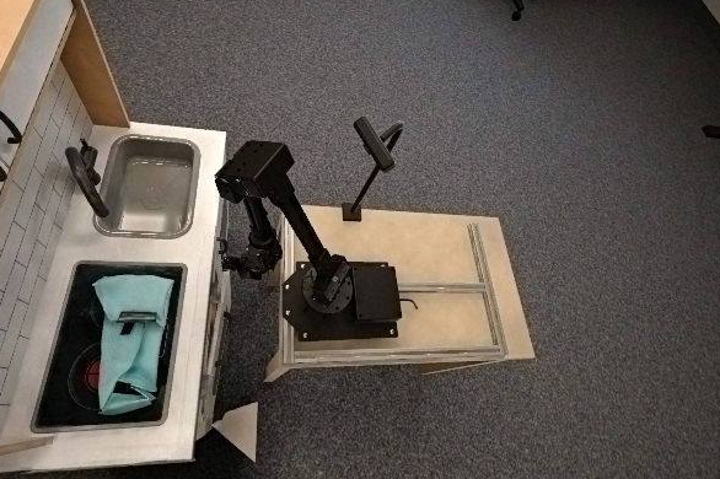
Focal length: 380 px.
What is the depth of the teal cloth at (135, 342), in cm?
62.8
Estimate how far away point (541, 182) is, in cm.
183.9
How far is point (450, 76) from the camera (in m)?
2.030
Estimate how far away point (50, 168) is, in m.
0.660
